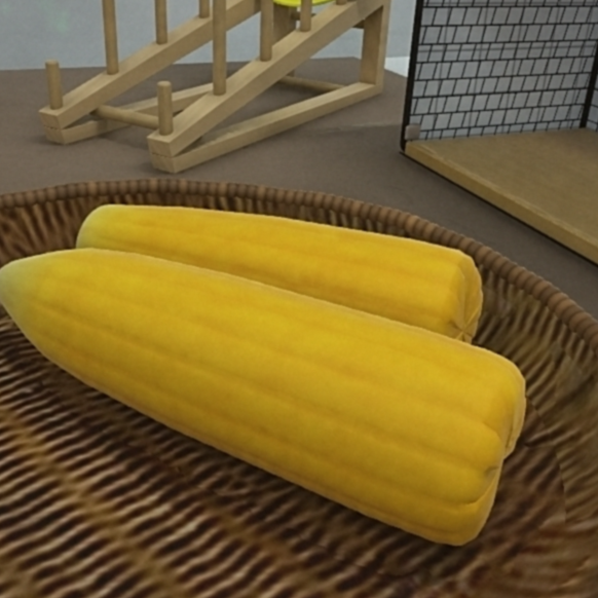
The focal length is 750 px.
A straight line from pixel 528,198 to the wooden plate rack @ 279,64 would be 213 mm long.
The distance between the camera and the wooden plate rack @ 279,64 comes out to 533 mm.
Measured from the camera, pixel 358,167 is 497 mm away.
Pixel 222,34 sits 476 mm from the camera.
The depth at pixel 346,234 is 248 mm.
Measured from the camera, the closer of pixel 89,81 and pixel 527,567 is pixel 527,567.
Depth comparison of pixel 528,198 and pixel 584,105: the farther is pixel 584,105.
